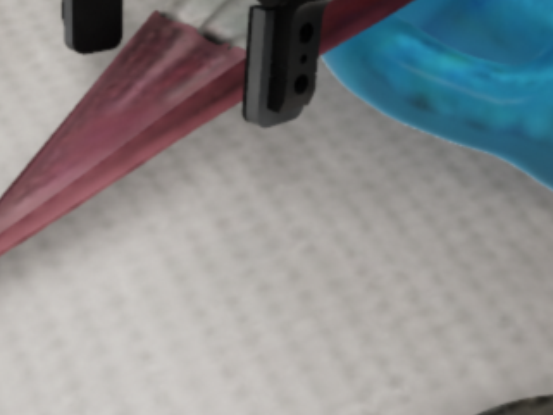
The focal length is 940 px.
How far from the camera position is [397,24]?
1.124 ft

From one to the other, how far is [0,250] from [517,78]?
0.600ft

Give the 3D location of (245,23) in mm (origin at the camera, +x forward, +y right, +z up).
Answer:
(341, -11, 67)

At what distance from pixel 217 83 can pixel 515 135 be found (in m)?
0.104

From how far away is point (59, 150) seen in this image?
0.325 meters

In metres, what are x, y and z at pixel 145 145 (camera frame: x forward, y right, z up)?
(0.312, -0.044, 0.021)

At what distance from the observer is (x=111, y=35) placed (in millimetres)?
353

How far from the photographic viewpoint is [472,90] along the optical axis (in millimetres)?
324

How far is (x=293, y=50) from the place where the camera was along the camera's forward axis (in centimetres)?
27.9

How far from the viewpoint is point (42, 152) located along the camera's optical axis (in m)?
0.329

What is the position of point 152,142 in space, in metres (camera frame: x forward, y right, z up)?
(0.313, -0.041, 0.022)

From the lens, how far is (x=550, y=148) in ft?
1.067

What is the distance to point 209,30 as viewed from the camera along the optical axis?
1.122 feet

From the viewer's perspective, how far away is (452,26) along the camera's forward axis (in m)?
0.370
